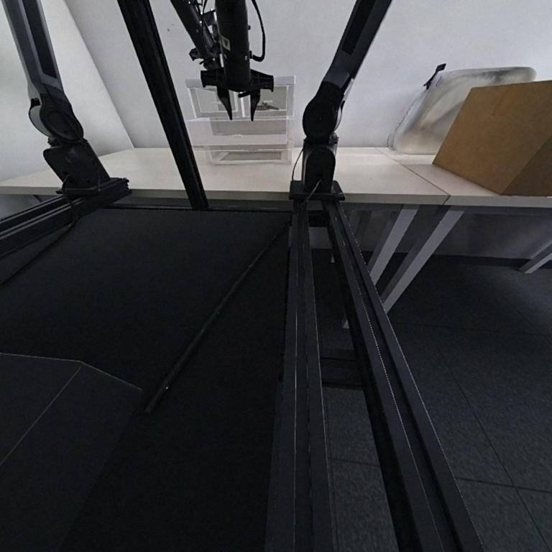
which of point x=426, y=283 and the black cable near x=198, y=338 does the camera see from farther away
point x=426, y=283
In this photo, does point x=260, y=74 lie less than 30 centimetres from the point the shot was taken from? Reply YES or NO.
NO
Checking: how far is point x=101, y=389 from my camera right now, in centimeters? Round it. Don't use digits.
twelve centimetres
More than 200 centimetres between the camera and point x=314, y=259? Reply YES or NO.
NO
